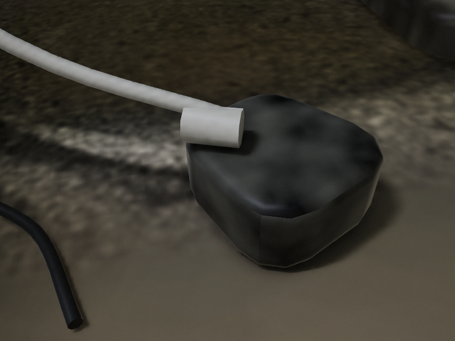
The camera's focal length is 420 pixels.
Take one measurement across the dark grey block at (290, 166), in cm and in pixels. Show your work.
Actual size ≈ 7.0 cm
Endpoints: (219, 228), (345, 119)
Size in pixels = √((345 - 219)² + (228 - 119)²) = 167 px
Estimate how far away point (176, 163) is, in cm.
21.9
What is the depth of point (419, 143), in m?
0.216
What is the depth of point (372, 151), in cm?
16.3
